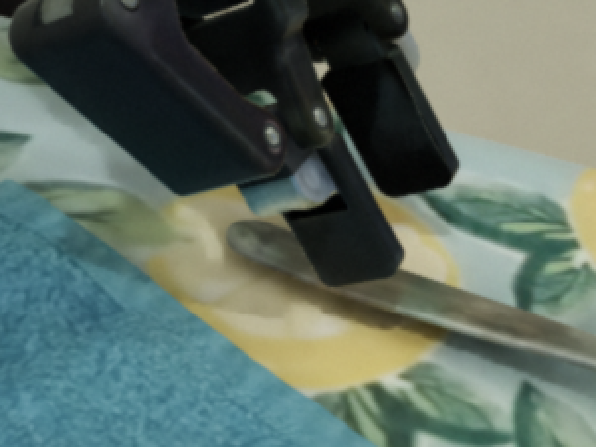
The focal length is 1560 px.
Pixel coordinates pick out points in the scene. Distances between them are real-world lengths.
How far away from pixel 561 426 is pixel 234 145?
0.371ft

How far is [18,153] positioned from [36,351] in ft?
0.248

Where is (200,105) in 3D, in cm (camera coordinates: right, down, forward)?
(-1.9, -2.3, 30.9)

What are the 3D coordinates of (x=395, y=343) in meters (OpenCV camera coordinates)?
(0.024, 0.029, 0.383)

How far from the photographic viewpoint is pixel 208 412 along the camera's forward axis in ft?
1.150

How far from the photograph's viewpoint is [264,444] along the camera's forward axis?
0.346m

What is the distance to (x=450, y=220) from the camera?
41.9cm

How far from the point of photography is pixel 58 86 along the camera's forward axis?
1.021ft

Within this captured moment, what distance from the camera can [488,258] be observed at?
0.411 meters

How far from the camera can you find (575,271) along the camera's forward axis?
0.412 m

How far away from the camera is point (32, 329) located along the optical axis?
35.9cm

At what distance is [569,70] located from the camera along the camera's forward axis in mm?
1781

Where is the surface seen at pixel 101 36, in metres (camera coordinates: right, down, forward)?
(-0.037, -0.036, 0.295)

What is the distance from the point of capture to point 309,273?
1.272 feet
